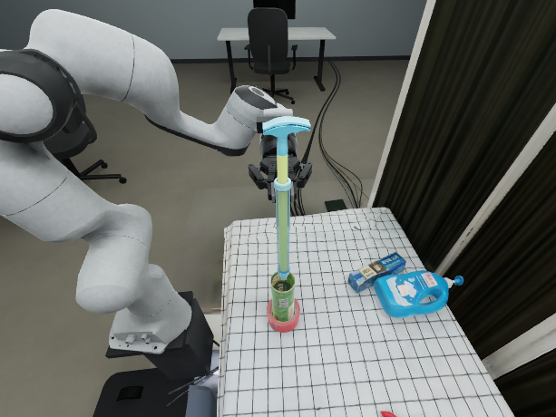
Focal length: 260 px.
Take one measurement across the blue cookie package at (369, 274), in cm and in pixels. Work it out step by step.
Real size ≈ 21.8 cm
Edge pixels: (349, 285), (403, 258)
Size in pixels = √((403 - 349)² + (285 - 258)²) = 60 px
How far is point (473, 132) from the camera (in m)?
1.00
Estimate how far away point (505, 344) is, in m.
0.85
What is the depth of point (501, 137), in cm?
92.6
